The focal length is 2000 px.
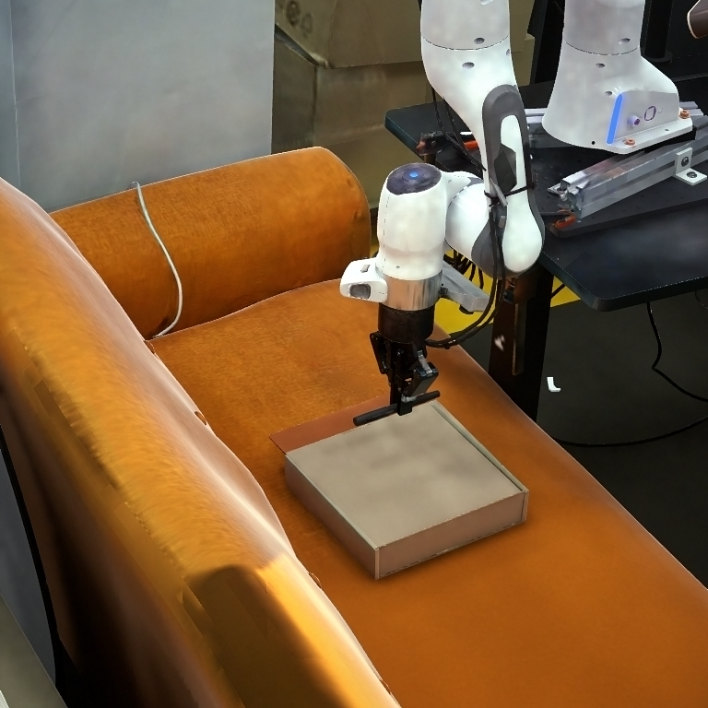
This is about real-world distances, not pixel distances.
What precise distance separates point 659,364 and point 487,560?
4.338ft

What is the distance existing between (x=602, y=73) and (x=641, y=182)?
0.176 metres

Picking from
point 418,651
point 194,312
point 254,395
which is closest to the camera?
point 418,651

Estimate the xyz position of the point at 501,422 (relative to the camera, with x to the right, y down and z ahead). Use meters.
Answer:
(0.217, 0.101, 2.941)

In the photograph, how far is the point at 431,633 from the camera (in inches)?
100.26

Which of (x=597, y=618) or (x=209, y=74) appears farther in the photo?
(x=209, y=74)

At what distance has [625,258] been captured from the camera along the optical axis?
108.50 inches

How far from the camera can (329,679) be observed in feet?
6.103

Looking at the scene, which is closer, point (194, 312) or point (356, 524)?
point (356, 524)

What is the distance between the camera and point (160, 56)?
3193 mm

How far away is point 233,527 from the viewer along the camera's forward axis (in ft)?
6.829

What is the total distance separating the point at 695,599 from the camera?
8.642 ft

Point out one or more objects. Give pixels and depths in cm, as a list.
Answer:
- beige box [409, 467]: 274.3 cm

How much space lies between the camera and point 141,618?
2102 millimetres

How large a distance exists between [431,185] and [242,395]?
0.587 meters

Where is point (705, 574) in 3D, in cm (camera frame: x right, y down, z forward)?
(59.1, 37.1, 335.6)

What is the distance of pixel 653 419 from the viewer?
3.733m

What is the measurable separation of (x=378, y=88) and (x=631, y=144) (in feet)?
4.069
